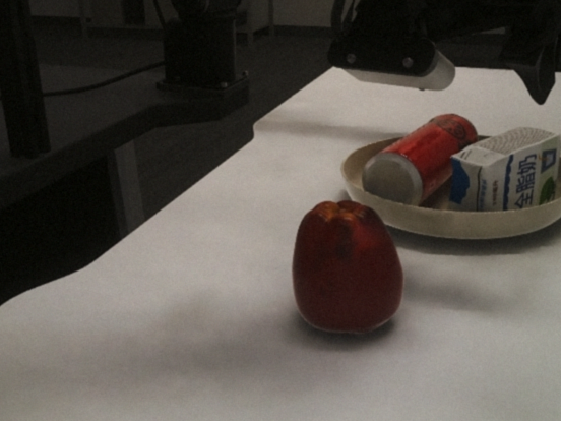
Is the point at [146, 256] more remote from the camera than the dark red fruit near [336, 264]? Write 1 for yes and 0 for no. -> 1
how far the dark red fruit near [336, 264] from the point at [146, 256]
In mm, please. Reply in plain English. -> It comes to 198 mm.
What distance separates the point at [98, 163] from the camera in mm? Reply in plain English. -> I'd say 962 mm.
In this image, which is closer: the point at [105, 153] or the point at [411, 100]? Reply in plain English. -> The point at [105, 153], I think.
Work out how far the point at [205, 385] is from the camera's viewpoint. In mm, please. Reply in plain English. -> It's about 444 mm away.
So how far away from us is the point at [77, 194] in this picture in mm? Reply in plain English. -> Roughly 932 mm from the viewpoint.
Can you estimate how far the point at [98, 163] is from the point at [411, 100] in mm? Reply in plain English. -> My estimate is 429 mm.
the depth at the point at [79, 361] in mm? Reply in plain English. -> It's 469 mm away.
